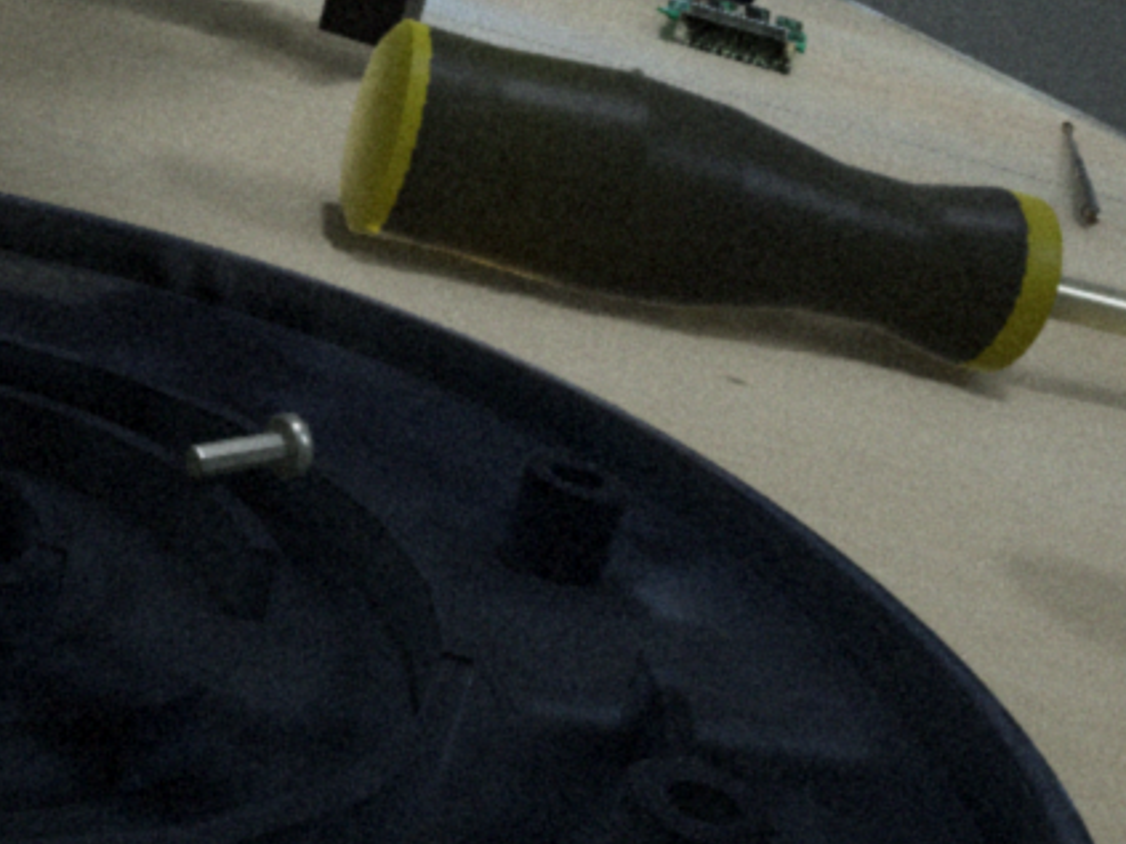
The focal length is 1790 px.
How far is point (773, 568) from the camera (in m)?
0.14
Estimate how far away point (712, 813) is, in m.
0.09
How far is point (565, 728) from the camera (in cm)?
10.9
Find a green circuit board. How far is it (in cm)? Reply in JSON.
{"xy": [701, 22], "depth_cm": 66.6}
